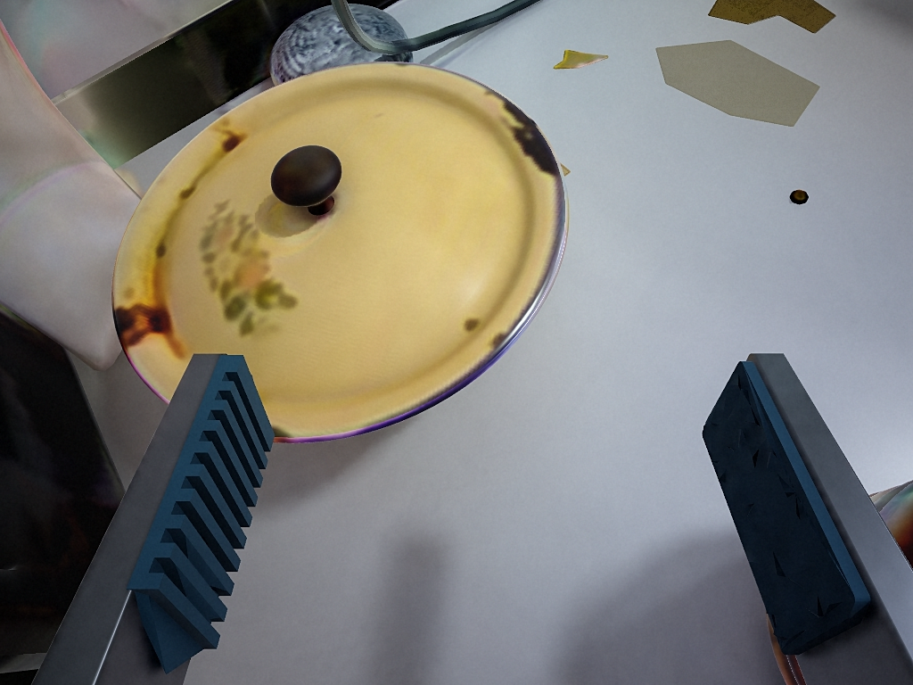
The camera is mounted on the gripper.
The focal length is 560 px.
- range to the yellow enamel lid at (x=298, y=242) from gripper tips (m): 0.099
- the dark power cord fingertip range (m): 0.291
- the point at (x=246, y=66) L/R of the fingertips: left
